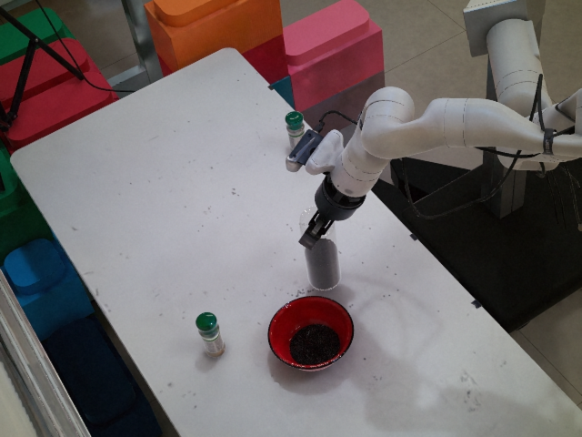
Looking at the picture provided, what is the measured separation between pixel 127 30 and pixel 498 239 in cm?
155.2

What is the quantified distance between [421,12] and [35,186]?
1572 millimetres

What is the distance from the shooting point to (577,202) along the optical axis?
2528 mm

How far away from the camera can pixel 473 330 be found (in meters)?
1.83

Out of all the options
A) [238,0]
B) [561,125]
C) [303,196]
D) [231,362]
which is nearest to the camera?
[561,125]

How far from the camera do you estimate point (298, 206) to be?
6.793 feet

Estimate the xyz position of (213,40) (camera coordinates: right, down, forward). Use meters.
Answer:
(-0.193, -0.441, 2.463)

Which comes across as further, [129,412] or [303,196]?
[129,412]

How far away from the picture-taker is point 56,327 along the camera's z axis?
240.1 cm

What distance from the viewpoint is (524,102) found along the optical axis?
1807 millimetres

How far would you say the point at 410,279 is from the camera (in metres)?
1.92

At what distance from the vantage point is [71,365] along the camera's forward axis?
2.31 metres

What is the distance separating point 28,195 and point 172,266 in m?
0.50

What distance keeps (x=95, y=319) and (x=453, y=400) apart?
1.03 meters

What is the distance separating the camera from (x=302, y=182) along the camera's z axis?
83.13 inches

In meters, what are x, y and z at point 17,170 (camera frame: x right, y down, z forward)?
(-0.614, -0.107, 2.231)

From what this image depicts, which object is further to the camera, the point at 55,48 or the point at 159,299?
the point at 55,48

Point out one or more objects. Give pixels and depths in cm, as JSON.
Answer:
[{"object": "green capped spice bottle", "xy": [213, 345], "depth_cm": 182.7}, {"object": "red bowl", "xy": [322, 310], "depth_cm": 185.7}, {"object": "black stand", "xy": [5, 122], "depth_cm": 237.9}]
